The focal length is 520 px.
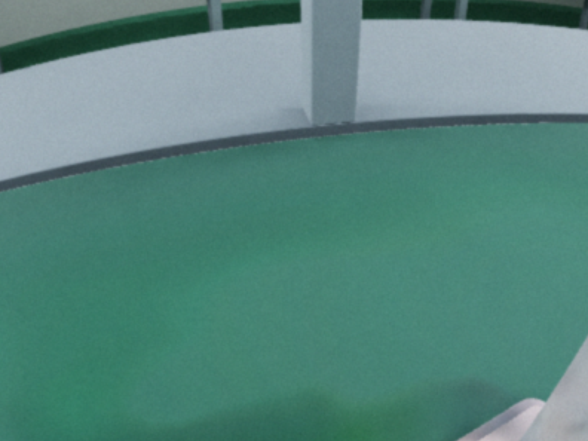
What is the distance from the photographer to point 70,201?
1.433ft

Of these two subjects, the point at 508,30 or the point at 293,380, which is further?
the point at 508,30

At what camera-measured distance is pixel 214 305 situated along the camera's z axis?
34.0 centimetres

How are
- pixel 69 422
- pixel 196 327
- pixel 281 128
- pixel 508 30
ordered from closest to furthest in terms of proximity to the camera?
pixel 69 422, pixel 196 327, pixel 281 128, pixel 508 30

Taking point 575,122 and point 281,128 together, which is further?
point 575,122

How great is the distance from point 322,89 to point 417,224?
0.526ft

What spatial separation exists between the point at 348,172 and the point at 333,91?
0.083 meters

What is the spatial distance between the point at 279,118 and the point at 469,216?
0.209 meters

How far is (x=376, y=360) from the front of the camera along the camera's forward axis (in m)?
0.303

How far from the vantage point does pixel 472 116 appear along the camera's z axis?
0.523m

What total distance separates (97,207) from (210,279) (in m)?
0.142

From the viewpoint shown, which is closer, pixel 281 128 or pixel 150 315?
pixel 150 315

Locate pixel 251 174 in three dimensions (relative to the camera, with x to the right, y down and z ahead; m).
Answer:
(-0.037, -0.041, 0.456)

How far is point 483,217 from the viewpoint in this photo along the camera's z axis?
408mm

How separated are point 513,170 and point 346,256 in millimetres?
206

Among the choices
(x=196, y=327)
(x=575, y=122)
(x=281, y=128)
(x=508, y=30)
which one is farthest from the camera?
(x=508, y=30)

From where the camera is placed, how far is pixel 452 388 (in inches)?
11.25

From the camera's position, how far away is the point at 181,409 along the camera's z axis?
0.914ft

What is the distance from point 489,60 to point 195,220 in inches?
18.49

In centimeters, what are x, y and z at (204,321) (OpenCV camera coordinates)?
(-5.8, 6.5, 32.9)

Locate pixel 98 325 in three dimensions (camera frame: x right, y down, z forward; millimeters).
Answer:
(-131, 68, 327)

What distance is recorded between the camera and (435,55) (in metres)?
0.650

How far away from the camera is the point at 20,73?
66.9 cm
